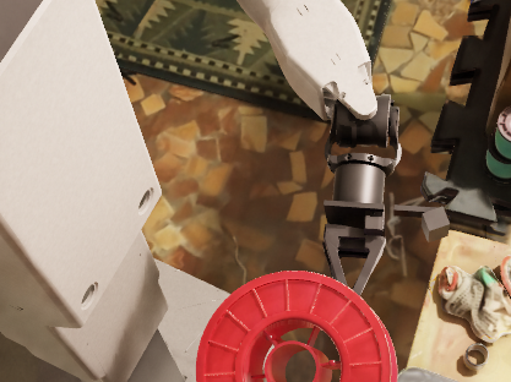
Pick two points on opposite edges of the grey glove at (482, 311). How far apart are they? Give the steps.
Actual size ≈ 12.1 cm
Edge pixels: (449, 265), (500, 336)
Apparent size = √((500 - 449)² + (336 - 265)²) = 87 px
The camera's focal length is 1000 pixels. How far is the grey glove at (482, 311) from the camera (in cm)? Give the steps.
Depth = focal length · actual size / apparent size = 1000 · 12.1 / 87 = 139.1 cm
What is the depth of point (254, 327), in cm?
100.7
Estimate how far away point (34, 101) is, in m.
0.754
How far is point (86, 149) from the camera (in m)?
0.877
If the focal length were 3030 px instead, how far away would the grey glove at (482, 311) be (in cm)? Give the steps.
Depth = focal length · actual size / apparent size = 3030 · 12.1 / 87 = 421.4 cm
